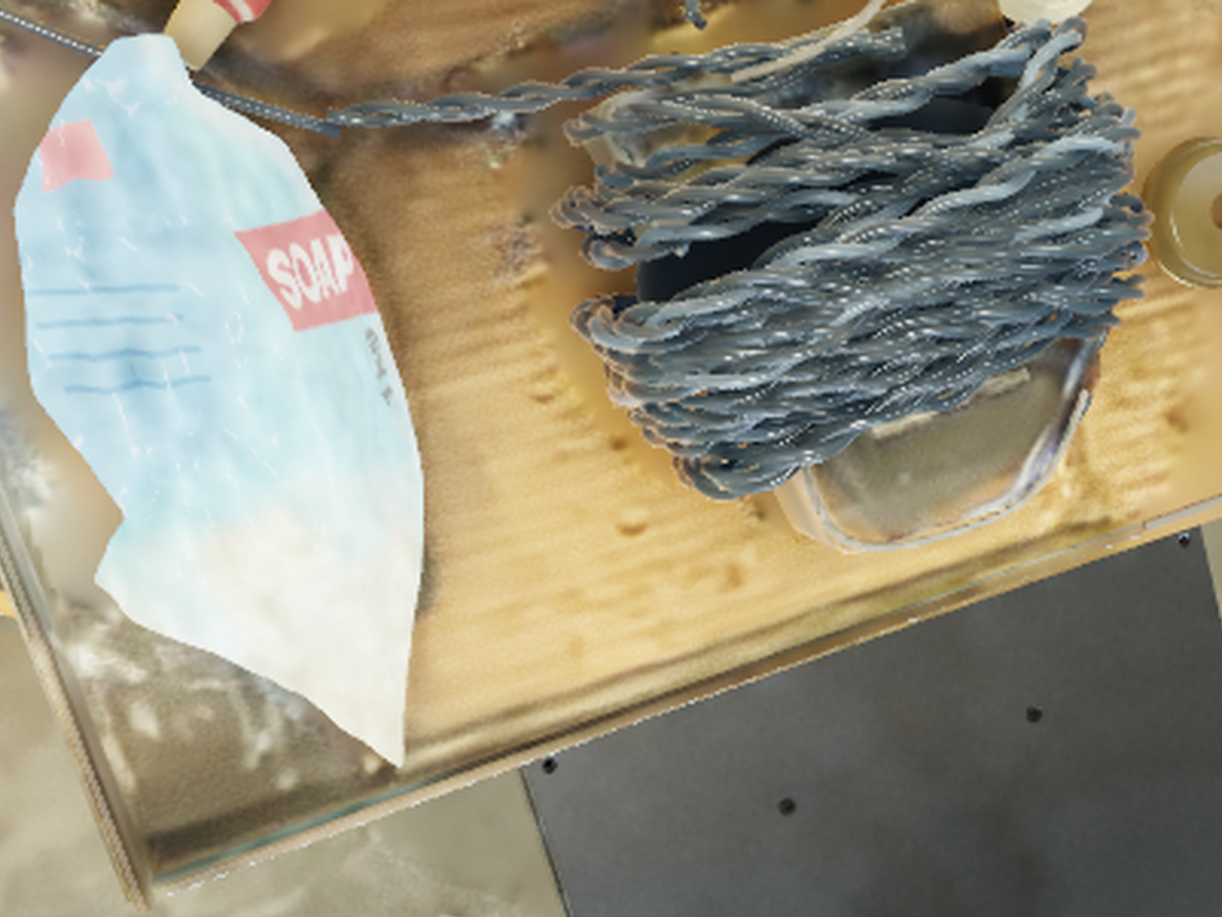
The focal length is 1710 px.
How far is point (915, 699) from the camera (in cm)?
117.3
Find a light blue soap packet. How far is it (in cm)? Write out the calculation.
Pixel: (269, 370)
Opposite edges: (106, 49), (324, 712)
Span in the image = √((324 − 106)² + (712 − 49)²) = 698 px
Actual span ≈ 15.9 cm
Distance from the camera = focal length × actual span / span in the image = 1710 × 15.9 / 698 = 39.0 cm
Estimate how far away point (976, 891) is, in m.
1.208
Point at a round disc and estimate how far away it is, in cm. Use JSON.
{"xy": [1217, 251], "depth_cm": 48.6}
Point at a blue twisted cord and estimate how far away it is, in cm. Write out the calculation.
Pixel: (870, 318)
Opposite edges: (575, 331), (1133, 166)
Span in the image = √((1133 − 575)² + (331 − 166)²) = 582 px
Actual span ≈ 13.8 cm
Distance from the camera = focal length × actual span / span in the image = 1710 × 13.8 / 582 = 40.5 cm
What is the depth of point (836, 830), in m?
1.169
